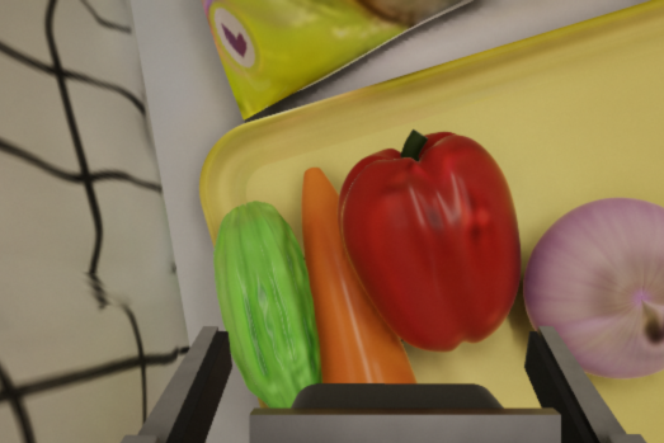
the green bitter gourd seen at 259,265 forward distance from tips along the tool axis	10.8 centimetres
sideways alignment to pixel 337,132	2.0 centimetres to the left
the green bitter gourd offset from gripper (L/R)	5.4 centimetres to the left
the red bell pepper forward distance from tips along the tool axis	7.4 centimetres
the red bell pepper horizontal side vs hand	right
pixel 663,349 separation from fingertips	14.2 centimetres
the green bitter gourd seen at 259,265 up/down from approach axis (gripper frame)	2.7 centimetres down
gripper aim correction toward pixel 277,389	4.4 centimetres to the left and 7.6 centimetres down
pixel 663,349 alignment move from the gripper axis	12.0 centimetres to the right and 4.4 centimetres down
